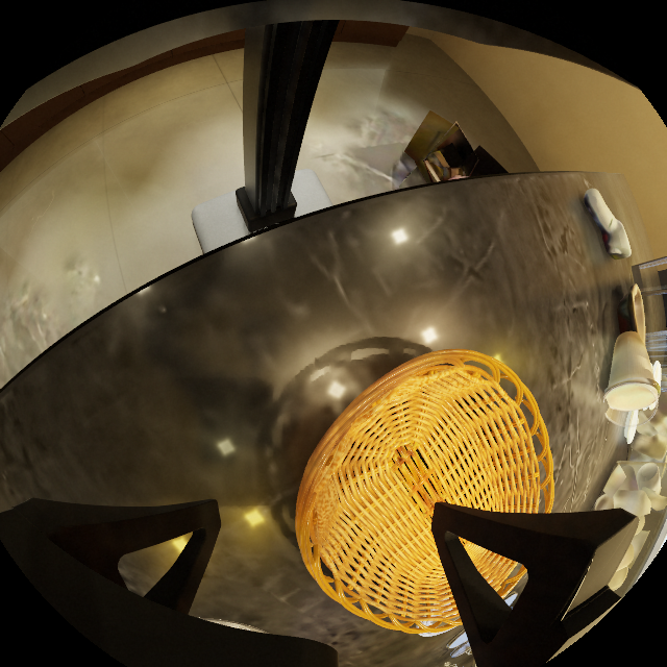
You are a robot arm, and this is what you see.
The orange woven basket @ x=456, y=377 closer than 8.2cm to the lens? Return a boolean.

False

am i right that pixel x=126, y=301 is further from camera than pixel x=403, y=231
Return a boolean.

False

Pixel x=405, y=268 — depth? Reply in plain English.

The z-distance from the camera to pixel x=405, y=268 is 15.9cm.

